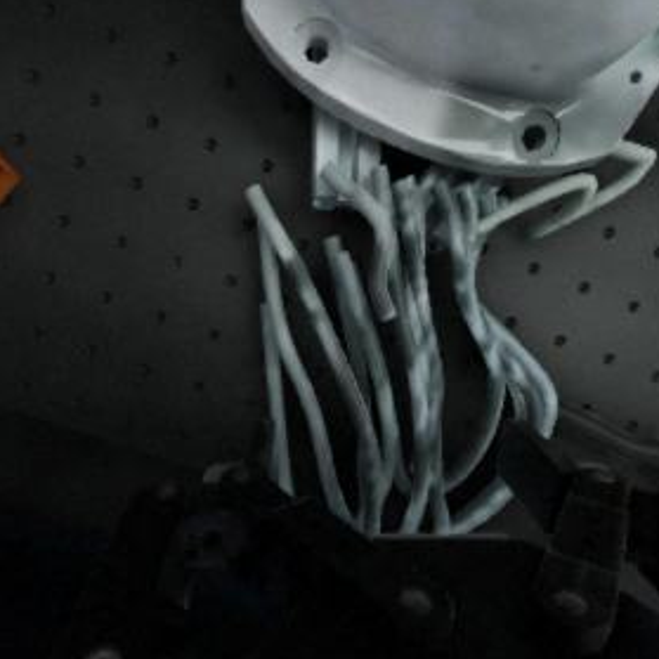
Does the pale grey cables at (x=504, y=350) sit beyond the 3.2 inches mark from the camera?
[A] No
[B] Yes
[B]
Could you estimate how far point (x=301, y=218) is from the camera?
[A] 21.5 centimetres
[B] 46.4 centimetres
[A]
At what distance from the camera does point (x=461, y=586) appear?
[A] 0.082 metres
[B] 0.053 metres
[A]
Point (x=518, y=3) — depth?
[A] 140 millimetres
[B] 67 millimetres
[A]
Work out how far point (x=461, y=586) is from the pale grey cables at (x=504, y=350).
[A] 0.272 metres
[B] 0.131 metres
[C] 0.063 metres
[B]
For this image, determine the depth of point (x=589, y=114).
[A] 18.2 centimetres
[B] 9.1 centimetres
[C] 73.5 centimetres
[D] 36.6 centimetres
[A]
